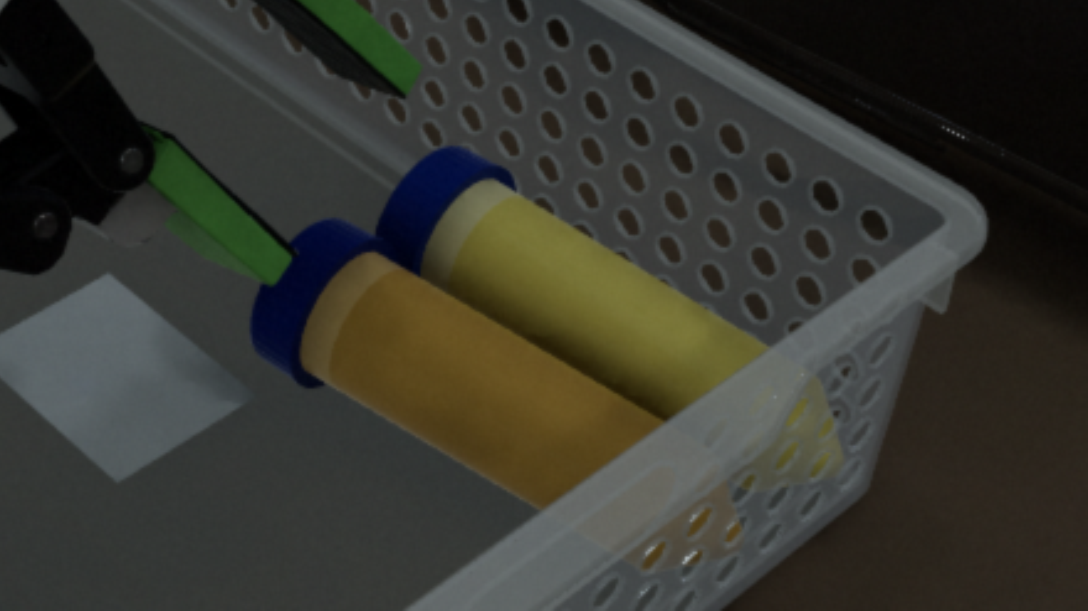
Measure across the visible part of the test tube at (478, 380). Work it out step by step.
Real size ≈ 2.8 cm
Endpoints: (437, 449), (509, 329)
Size in pixels = √((509 - 437)² + (449 - 329)²) = 140 px
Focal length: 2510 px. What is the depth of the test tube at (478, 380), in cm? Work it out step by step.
Distance = focal length × real size / size in pixels = 2510 × 2.8 / 140 = 50.2 cm
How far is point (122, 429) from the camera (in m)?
0.512
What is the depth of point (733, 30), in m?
0.566
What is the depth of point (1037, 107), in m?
0.605
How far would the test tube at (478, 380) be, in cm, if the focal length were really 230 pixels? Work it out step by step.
Distance = focal length × real size / size in pixels = 230 × 2.8 / 140 = 4.6 cm
